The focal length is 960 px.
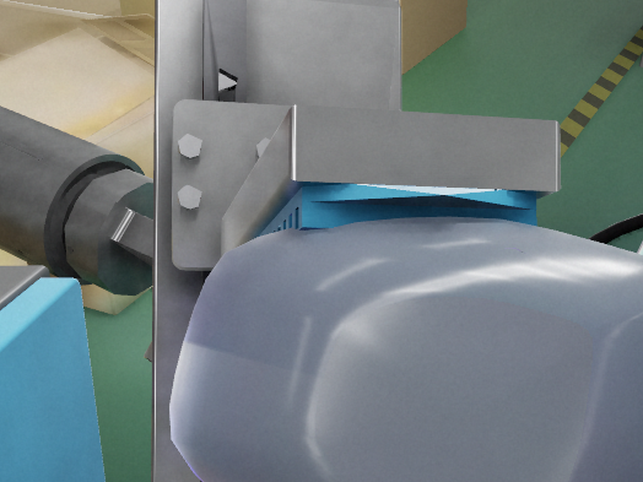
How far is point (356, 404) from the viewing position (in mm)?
68

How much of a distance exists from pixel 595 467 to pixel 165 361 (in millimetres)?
108

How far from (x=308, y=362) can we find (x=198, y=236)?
0.285 ft

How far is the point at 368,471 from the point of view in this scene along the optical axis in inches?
2.65

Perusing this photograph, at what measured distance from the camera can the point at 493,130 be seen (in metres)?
0.078

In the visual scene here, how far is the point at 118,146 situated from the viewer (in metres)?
1.900

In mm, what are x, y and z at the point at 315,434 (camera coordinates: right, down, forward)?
(0, 14, 68)

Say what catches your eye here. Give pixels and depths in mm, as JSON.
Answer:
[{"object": "grey cap", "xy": [497, 417], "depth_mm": 67}]

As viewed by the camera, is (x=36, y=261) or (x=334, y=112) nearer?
(x=334, y=112)

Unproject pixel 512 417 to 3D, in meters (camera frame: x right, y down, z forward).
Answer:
(0.014, 0.013, 0.067)

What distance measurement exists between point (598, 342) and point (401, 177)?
20mm

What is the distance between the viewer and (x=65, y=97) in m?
1.984

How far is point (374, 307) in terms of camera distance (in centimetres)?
6.9

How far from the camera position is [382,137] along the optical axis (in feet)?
0.250

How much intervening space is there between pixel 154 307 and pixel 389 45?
0.063 m

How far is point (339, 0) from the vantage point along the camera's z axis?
0.579ft

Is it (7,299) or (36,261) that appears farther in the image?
(36,261)
